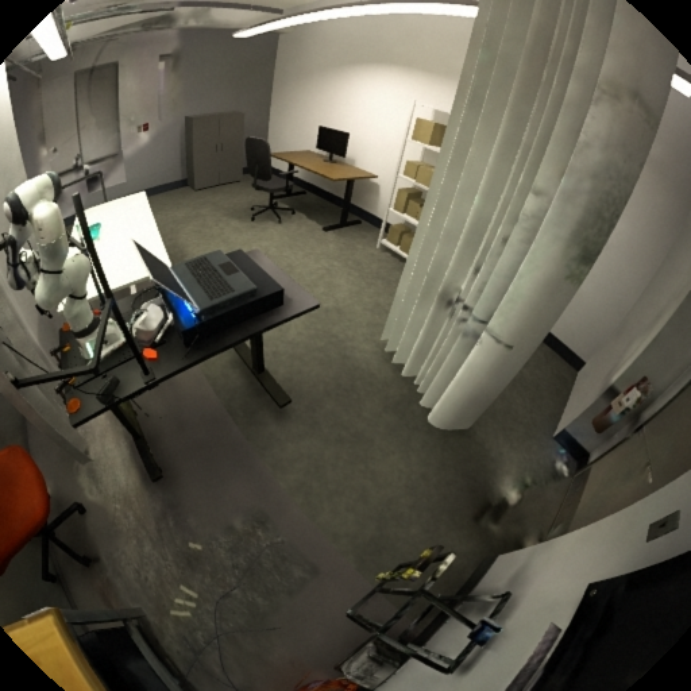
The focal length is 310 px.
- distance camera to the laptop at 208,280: 122 cm
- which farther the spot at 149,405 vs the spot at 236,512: the spot at 149,405
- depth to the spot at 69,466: 127 cm
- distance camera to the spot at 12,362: 79 cm
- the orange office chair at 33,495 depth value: 69 cm
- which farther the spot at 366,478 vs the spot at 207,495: the spot at 366,478
